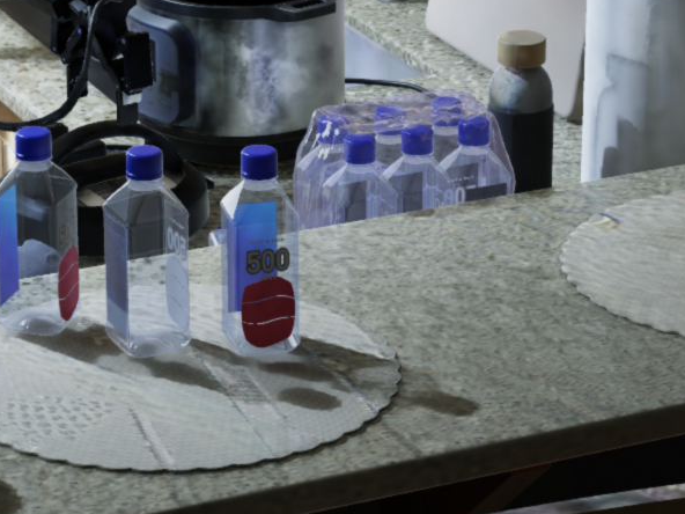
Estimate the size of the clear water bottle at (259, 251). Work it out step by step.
Real size ≈ 15.5 cm
Edge pixels: (259, 180), (261, 355)
Apparent size = √((261 − 259)² + (355 − 180)²) = 175 px
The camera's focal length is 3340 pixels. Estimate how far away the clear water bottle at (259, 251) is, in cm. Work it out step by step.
Depth = focal length × real size / apparent size = 3340 × 15.5 / 175 = 295.8 cm
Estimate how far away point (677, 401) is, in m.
2.82
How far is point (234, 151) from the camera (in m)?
3.63
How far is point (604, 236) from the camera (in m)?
3.15
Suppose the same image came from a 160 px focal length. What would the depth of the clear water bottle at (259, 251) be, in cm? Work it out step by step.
Depth = focal length × real size / apparent size = 160 × 15.5 / 175 = 14.2 cm
